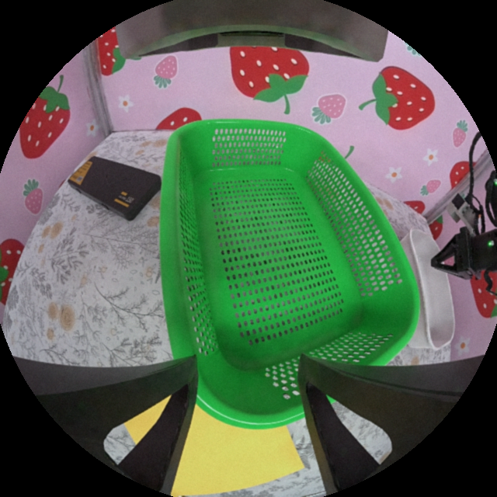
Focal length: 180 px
How close are the fingertips to the green plastic basket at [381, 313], distance-wise? Use a full sentence. The gap from the gripper tips to the green plastic basket is around 8.3 inches.
what correction lines the end effector up with the black box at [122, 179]? horizontal and vertical
Use a full sentence. Getting the TCP in line with the black box takes 8.8 inches to the left and 7.4 inches up.
Project the fingertip-to-black box vector onto the approach axis: how long is it? Use a full sentence. Counting only the direction the gripper points, the black box is ahead of the jaw tips by 6.6 inches.
Sideways and up-down adjustment to point the claw at the point at [173, 262]? Use a full sentence. To point right at the point at [173, 262], I need to shift 2.1 inches to the left and 1.9 inches up.
How should I move, left or right, to get my gripper in line with the point at [47, 231]? Use a full sentence. Relative to my fingers, the point at [47, 231] is on my left.
Are my fingertips within 9.6 inches of the point at [318, 328]? (Y/N) Y
How far forward is the point at [173, 262], measured from the fingertips along where the gripper points? Use a full sentence. The point at [173, 262] lies ahead of the gripper tips, along the gripper axis, by 2.0 inches.
